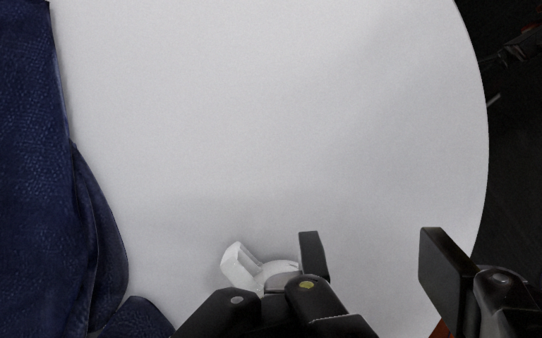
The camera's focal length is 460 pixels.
Which has the larger depth value, point column 56, row 77 or point column 494, row 96?
1: point column 494, row 96
2: point column 56, row 77

1

Is point column 236, row 324 further back in the scene than point column 455, row 163?
1: Yes
2: No

2

the depth at point column 362, row 298?
1: 45 centimeters
2: 161 centimeters
3: 85 centimeters

1

Camera distance of point column 444, row 335?
1: 126 centimeters
2: 69 centimeters
3: 228 centimeters

1

How far off is point column 200, row 98 from whoever took this picture?
1: 41 centimeters
2: 71 centimeters

1

